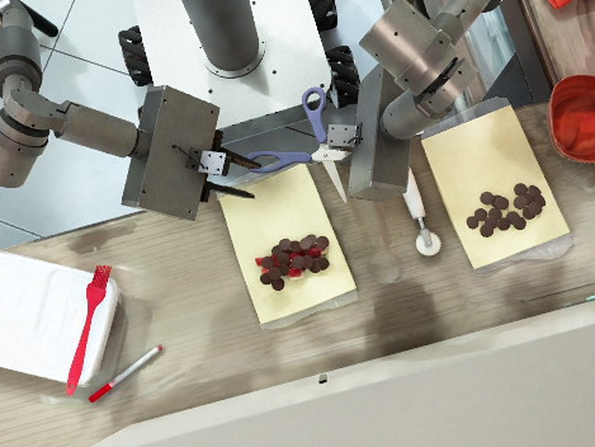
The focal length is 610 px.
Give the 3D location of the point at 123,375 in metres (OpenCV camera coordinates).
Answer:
(-0.285, 0.249, 0.997)

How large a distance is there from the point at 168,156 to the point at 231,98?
40.20 inches

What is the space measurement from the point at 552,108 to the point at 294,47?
0.880 meters

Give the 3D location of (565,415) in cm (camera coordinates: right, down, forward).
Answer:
(28.8, 20.7, 67.4)

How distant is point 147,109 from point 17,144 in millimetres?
166

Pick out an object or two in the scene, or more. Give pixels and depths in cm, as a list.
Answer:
- blue handled scissors [317,125]: 86.6 cm
- pale yellow rectangular sheet [264,227]: 103.2 cm

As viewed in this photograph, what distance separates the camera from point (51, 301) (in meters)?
0.971

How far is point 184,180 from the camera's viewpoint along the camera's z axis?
747 millimetres

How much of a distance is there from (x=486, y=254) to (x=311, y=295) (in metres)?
0.291

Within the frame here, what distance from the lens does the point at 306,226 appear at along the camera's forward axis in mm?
1029

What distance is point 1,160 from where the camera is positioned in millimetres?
635

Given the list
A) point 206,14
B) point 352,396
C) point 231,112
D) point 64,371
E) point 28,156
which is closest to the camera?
point 28,156

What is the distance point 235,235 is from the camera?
1028 millimetres

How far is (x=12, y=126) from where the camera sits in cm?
62.1

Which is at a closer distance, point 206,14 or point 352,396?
point 352,396

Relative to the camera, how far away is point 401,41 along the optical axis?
53.2 cm

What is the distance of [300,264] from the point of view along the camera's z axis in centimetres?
100.4

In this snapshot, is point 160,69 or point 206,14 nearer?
point 206,14
